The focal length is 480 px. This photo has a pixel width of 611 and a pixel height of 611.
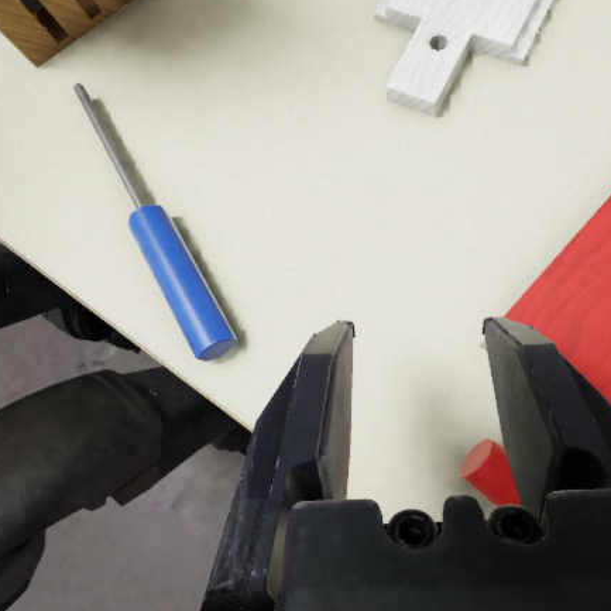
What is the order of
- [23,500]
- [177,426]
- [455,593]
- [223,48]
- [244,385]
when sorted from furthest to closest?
[177,426], [23,500], [223,48], [244,385], [455,593]

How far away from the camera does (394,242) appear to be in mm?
184

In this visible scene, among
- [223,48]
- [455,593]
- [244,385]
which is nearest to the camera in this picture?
[455,593]

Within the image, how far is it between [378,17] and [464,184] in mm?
87

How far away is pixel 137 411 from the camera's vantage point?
389mm

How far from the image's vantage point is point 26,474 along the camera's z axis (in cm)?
32.5

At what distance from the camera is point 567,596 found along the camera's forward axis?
0.038 m

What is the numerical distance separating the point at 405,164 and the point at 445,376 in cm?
8.6

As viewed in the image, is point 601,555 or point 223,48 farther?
point 223,48

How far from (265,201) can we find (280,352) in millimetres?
64

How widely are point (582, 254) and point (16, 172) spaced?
238mm

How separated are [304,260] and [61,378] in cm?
104.8

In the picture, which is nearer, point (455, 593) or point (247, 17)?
point (455, 593)

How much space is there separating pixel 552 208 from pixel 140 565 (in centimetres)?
101.6

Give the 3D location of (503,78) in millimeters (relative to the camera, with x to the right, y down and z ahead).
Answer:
(82, -93, 193)

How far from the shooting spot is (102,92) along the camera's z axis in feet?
0.771

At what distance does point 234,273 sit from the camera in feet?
0.640

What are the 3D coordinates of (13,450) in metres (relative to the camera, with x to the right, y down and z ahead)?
(-0.190, 0.096, 0.334)

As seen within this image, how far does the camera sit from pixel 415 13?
0.199 m

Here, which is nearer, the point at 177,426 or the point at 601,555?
the point at 601,555

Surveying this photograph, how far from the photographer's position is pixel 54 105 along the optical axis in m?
0.239

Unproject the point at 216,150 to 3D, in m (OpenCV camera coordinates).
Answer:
(-0.037, -0.066, 0.213)

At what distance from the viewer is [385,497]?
159mm
